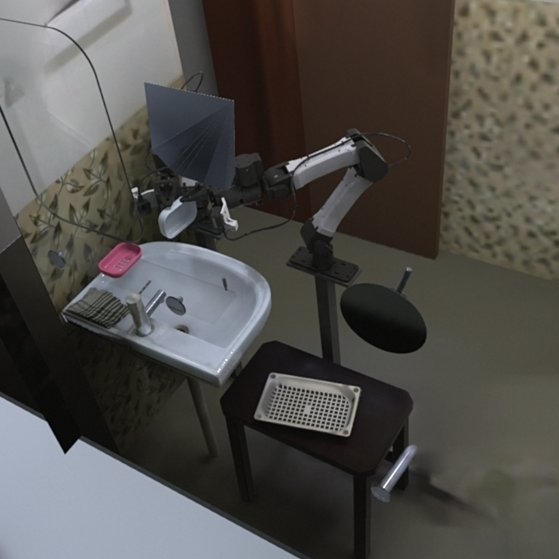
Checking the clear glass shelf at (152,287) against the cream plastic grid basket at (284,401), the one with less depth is the clear glass shelf.
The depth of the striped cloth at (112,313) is 212 cm.
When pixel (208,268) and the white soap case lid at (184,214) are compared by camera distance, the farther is pixel (208,268).
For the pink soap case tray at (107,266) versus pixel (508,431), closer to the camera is the pink soap case tray at (107,266).
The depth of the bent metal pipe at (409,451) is 190 cm.
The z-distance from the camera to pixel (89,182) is 213 cm.
